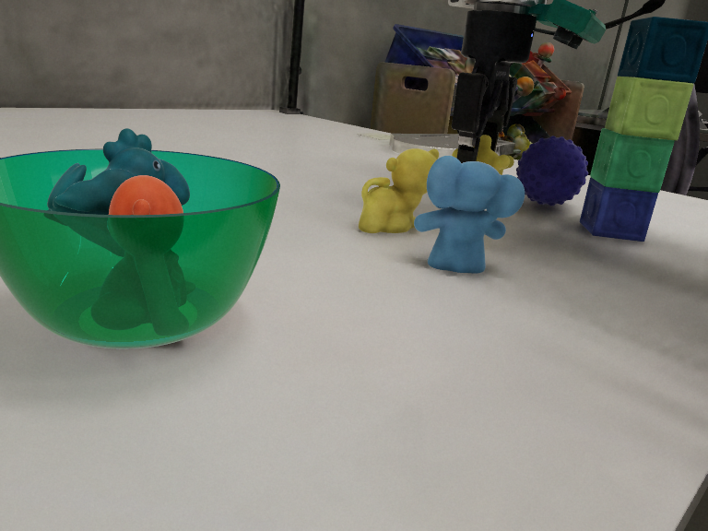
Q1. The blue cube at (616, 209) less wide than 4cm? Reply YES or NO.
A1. NO

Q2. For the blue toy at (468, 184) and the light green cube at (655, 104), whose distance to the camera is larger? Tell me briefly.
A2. Probably the light green cube.

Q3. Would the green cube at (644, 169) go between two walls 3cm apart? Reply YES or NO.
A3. NO

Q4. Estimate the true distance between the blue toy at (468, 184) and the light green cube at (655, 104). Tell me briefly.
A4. Estimated: 25.2cm.

